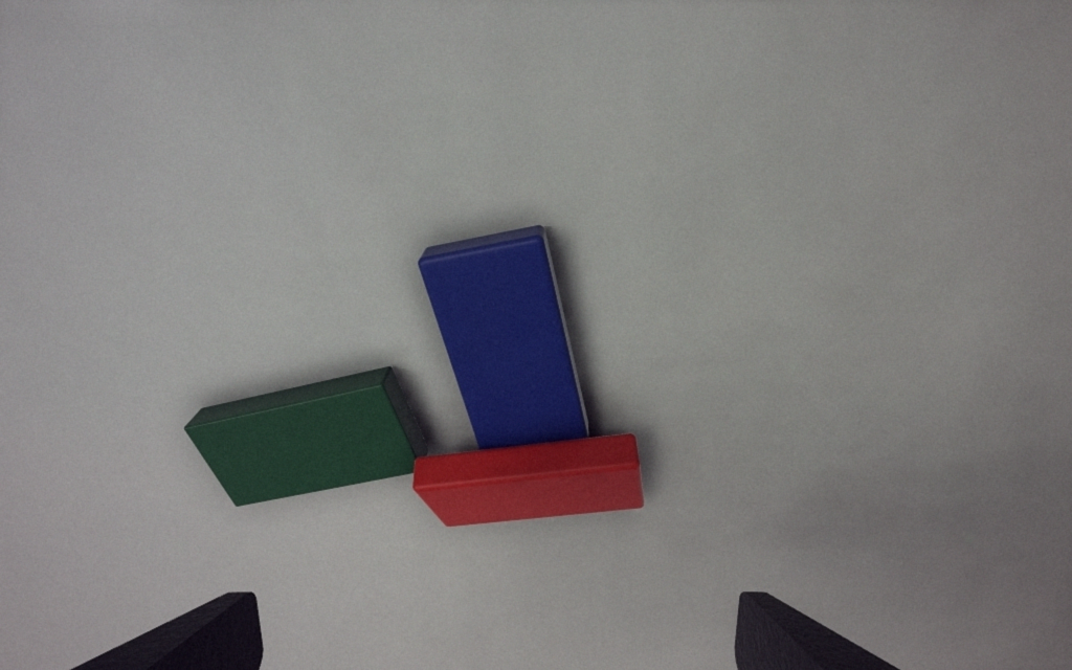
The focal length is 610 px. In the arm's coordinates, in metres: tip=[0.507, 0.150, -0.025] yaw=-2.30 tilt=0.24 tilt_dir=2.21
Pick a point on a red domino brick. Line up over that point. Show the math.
Red domino brick: pixel (594, 470)
Going straight down, the gripper lands at: (523, 408)
Error right in the picture ≈ 0.013 m
Error up in the picture ≈ -0.009 m
Picture right, in the arm's axes = (cos(yaw), sin(yaw)) = (cos(-2.30), sin(-2.30)) = (-0.666, -0.746)
Picture up, in the arm's axes = (-sin(yaw), cos(yaw)) = (0.746, -0.666)
Move = error right × picture right + error up × picture up = 0.013 × (-0.666, -0.746) + (-0.009) × (0.746, -0.666) = (-0.015, -0.004) m
New position = tip + move = (0.507, 0.150) + (-0.015, -0.004) = (0.492, 0.146) m
Length of the move = √((-0.015)² + (-0.004)²) = 0.016 m
Lined up before the move (within 0.02 m)? 0.016 < 0.02, so yes
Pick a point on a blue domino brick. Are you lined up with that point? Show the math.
Blue domino brick: pixel (474, 299)
Going straight down, the gripper lands at: (523, 408)
Error right in the picture ≈ -0.008 m
Error up in the picture ≈ 0.021 m
Picture right, in the arm's axes = (cos(yaw), sin(yaw)) = (cos(-2.30), sin(-2.30)) = (-0.666, -0.746)
Picture up, in the arm's axes = (-sin(yaw), cos(yaw)) = (0.746, -0.666)
Move = error right × picture right + error up × picture up = -0.008 × (-0.666, -0.746) + 0.021 × (0.746, -0.666) = (0.021, -0.008) m
New position = tip + move = (0.507, 0.150) + (0.021, -0.008) = (0.528, 0.142) m
Length of the move = √(0.021² + (-0.008)²) = 0.022 m
Lined up (within 0.02 m)? 0.022 ≥ 0.02, so no
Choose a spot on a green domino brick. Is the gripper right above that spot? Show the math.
Green domino brick: pixel (238, 436)
Going straight down, the gripper lands at: (523, 408)
Error right in the picture ≈ -0.056 m
Error up in the picture ≈ -0.008 m
Picture right, in the arm's axes = (cos(yaw), sin(yaw)) = (cos(-2.30), sin(-2.30)) = (-0.666, -0.746)
Picture up, in the arm's axes = (-sin(yaw), cos(yaw)) = (0.746, -0.666)
Move = error right × picture right + error up × picture up = -0.056 × (-0.666, -0.746) + (-0.008) × (0.746, -0.666) = (0.031, 0.047) m
New position = tip + move = (0.507, 0.150) + (0.031, 0.047) = (0.538, 0.197) m
Length of the move = √(0.031² + 0.047²) = 0.056 m
Lined up (within 0.02 m)? 0.056 ≥ 0.02, so no
